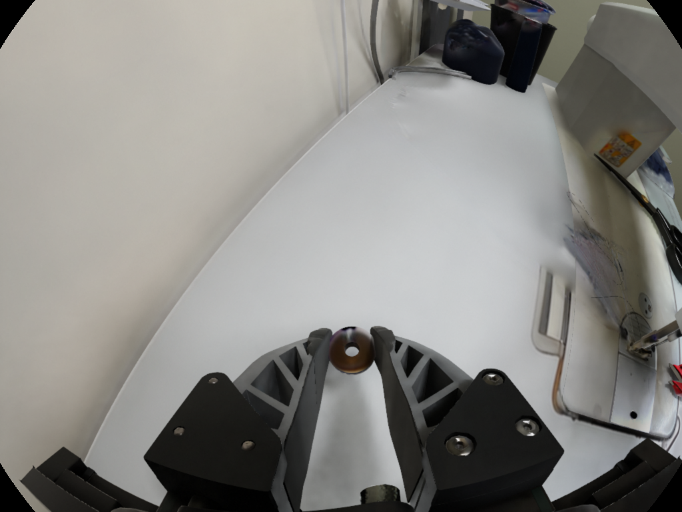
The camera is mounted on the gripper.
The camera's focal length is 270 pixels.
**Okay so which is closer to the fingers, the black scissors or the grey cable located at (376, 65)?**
The grey cable

